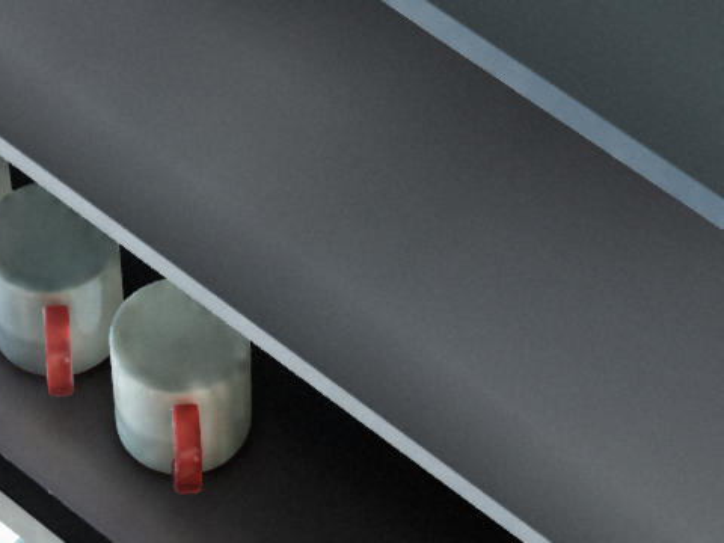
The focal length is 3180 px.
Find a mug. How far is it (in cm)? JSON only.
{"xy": [207, 376], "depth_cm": 182.9}
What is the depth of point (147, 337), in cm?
184.5
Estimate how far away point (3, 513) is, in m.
1.922
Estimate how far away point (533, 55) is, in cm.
117.7
